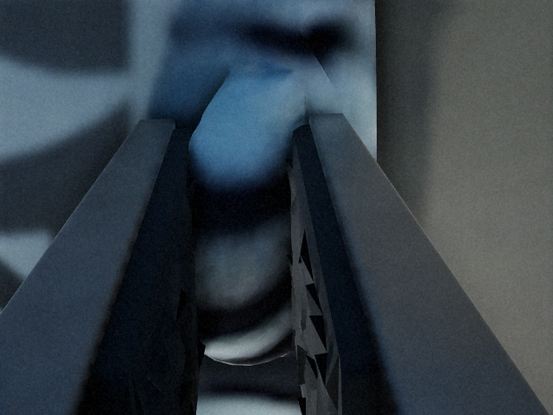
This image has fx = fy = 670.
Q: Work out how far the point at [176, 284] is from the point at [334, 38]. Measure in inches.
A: That's roughly 1.4 in.
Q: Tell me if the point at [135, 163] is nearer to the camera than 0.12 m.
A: Yep
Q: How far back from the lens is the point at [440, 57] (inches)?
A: 3.5 in from the camera.
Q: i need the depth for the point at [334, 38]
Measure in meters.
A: Roughly 0.073 m.
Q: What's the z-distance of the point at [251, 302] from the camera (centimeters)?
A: Close to 7.0 cm.
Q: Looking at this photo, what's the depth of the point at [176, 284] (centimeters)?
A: The point at [176, 284] sits about 5.2 cm away.
